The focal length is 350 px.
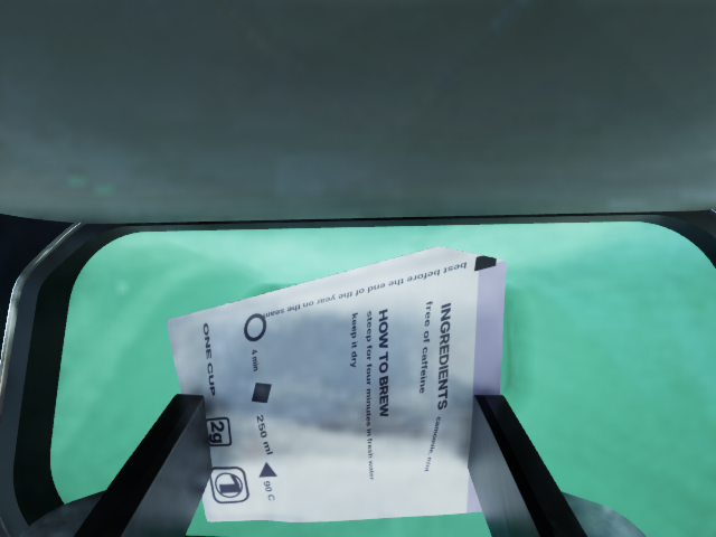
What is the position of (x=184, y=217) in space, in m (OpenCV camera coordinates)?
(-0.058, -0.017, 0.116)

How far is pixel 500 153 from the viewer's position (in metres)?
0.066

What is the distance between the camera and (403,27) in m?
0.035

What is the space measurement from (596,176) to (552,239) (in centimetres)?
7.7

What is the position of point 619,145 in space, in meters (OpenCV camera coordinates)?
(0.047, -0.022, 0.063)

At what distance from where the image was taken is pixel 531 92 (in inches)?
1.81

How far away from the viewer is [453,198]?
96 mm

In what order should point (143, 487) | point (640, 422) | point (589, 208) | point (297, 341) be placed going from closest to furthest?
point (143, 487) → point (297, 341) → point (589, 208) → point (640, 422)

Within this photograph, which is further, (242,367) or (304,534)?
(304,534)

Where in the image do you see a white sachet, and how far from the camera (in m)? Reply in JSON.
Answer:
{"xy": [337, 355], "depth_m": 0.083}

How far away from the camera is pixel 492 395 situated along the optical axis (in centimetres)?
8.5

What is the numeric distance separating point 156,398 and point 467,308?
17.0 centimetres

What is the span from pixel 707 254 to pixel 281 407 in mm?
144

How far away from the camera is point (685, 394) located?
0.436ft

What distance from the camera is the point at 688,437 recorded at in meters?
0.131

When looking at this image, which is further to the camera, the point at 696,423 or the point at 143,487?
the point at 696,423

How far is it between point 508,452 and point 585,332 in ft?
0.521

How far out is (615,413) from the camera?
0.557 feet
